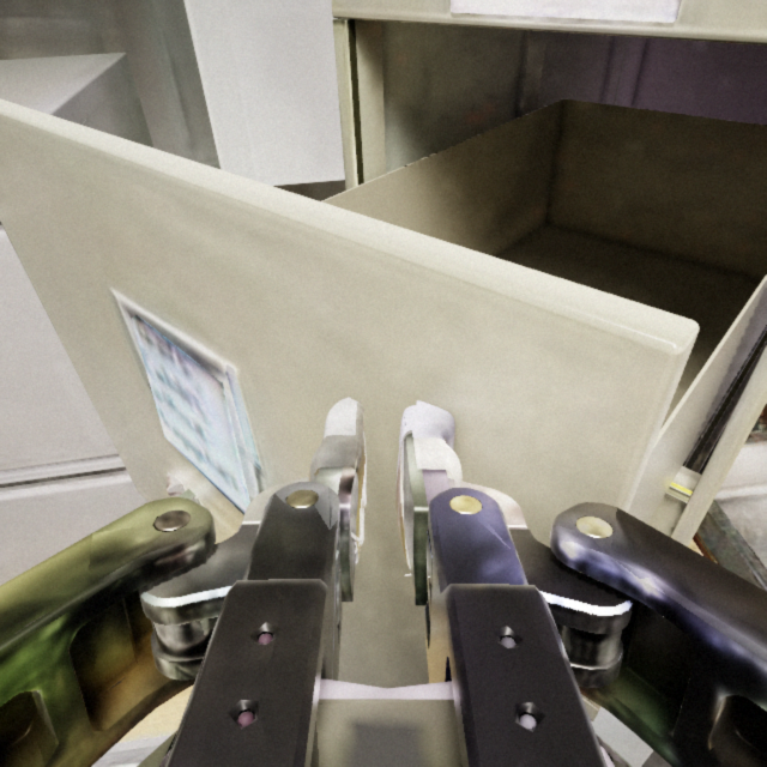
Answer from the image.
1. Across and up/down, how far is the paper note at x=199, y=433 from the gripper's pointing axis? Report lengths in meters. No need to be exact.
0.08 m to the left; 0.05 m down
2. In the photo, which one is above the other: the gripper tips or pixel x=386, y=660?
the gripper tips
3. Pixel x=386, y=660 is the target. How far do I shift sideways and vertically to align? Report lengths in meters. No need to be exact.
0.00 m to the right; 0.14 m down
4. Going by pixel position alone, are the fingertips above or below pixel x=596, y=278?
below
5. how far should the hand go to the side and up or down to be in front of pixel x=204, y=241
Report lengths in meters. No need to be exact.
0.05 m to the left; 0.04 m up
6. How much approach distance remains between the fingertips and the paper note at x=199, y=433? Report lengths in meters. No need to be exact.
0.10 m
